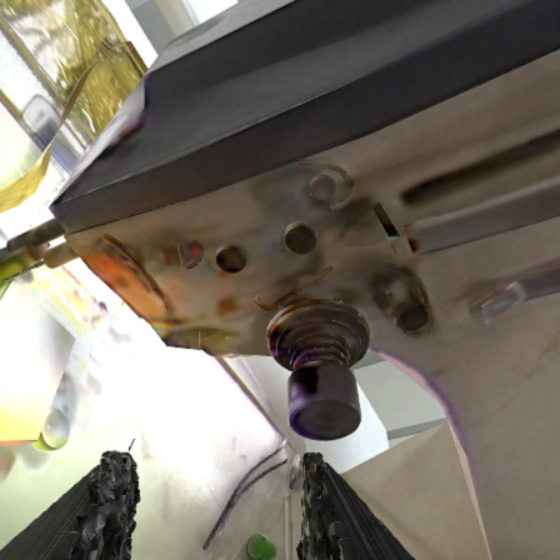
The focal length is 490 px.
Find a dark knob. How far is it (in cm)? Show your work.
Location: (321, 413)
Edge pixels: (324, 360), (324, 441)
Size in the image = 441 - 360 = 81 px
Actual size ~ 1.9 cm
Distance = focal length * actual size / size in the image = 490 * 1.9 / 81 = 11.5 cm
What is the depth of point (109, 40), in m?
0.349
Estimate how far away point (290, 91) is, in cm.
10.6
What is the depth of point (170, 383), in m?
0.275
